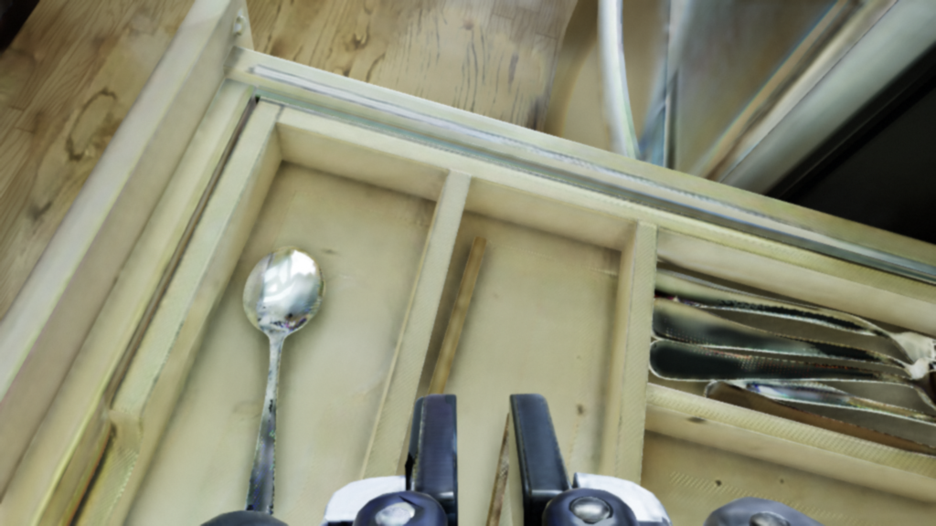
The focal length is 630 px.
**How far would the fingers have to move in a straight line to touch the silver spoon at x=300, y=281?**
19 cm

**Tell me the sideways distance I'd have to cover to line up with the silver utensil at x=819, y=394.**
right: 17 cm

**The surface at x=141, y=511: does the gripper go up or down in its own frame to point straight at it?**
down

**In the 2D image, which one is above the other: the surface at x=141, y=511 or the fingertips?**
the fingertips

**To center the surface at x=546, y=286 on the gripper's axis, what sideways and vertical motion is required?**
right: 4 cm, then down: 2 cm

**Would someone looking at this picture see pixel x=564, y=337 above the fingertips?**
yes

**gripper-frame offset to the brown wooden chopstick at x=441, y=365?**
left: 1 cm, then down: 5 cm, then forward: 16 cm

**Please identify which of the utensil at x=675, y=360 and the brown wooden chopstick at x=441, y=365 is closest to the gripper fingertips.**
the brown wooden chopstick

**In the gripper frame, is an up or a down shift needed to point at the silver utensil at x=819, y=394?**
down

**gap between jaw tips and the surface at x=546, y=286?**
20 cm

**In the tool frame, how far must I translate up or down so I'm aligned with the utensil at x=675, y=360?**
down: 6 cm

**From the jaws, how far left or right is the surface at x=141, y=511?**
left: 13 cm

